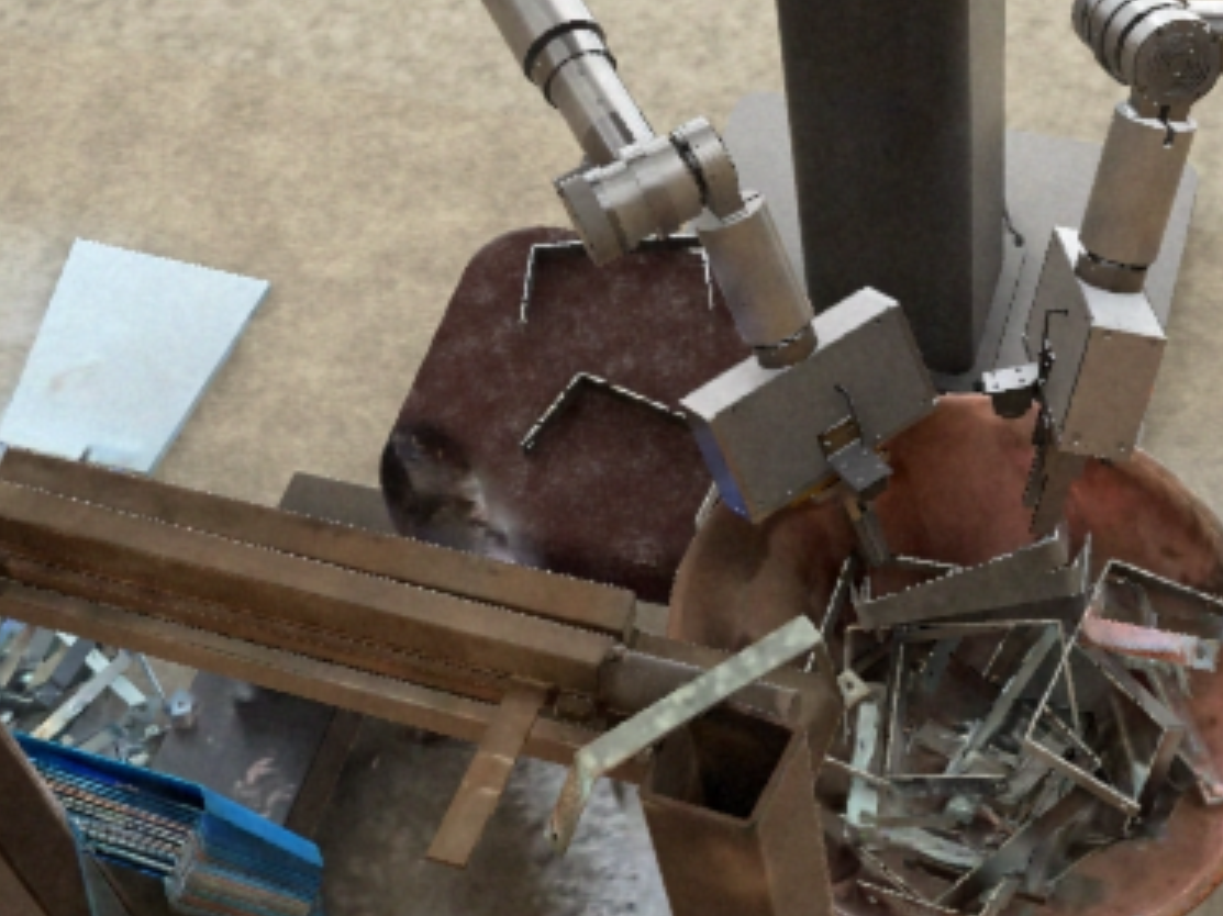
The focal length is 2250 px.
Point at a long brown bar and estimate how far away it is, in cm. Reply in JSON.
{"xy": [496, 660], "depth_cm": 119.3}
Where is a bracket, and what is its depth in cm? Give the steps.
Position in the image: (941, 591)
Edges: (854, 607), (1071, 535)
Size in pixels = √((1071 − 854)² + (607 − 535)²) = 229 px
Physical size ≈ 15.0 cm
Distance from the camera = focal length × physical size ÷ size in pixels = 2250 × 15.0 ÷ 229 = 147.4 cm
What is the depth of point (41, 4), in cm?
274.3
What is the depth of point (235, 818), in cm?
171.6
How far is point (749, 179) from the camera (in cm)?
234.4
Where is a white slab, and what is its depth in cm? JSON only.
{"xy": [80, 370], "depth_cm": 235.2}
